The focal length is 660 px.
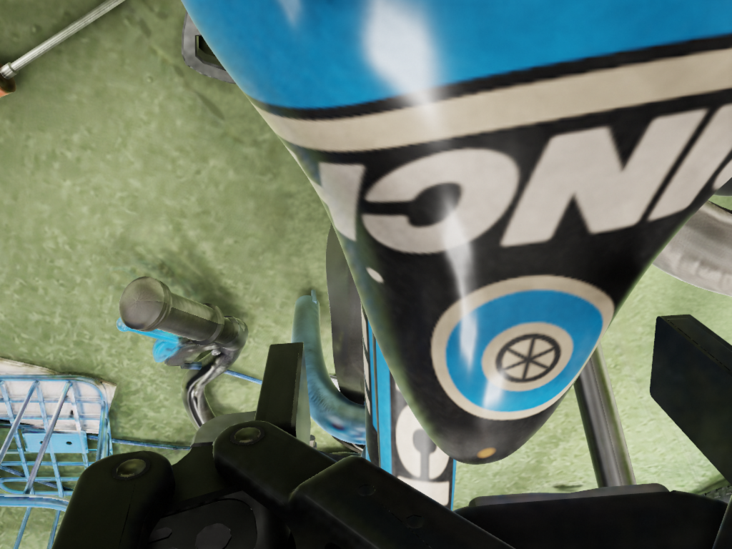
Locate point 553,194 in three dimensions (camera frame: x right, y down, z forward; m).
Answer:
(0.033, -0.014, 0.117)

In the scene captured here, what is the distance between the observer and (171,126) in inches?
20.45

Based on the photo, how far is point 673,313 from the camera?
2.334 feet

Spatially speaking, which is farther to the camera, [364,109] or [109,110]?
[109,110]

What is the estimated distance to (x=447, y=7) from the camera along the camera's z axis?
8.9 cm

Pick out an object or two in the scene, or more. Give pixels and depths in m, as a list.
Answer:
- orange screwdriver (9, 74): 0.465 m
- white board (8, 369): 0.653 m
- blue wire basket (31, 436): 0.705 m
- black handlebar (207, 325): 0.555 m

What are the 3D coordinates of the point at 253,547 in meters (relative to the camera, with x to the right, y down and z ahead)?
(-0.019, 0.047, 0.112)

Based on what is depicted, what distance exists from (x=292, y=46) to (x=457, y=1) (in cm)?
2.5

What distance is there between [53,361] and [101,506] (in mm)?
628

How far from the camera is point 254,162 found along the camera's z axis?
1.794 ft

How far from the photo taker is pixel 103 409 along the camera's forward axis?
675 mm

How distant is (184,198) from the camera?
0.561 meters

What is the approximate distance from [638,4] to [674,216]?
0.050m

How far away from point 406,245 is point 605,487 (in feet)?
0.182

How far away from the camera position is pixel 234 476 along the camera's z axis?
106mm

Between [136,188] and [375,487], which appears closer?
[375,487]

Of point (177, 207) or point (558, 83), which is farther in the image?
point (177, 207)

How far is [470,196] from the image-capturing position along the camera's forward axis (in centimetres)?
11.7
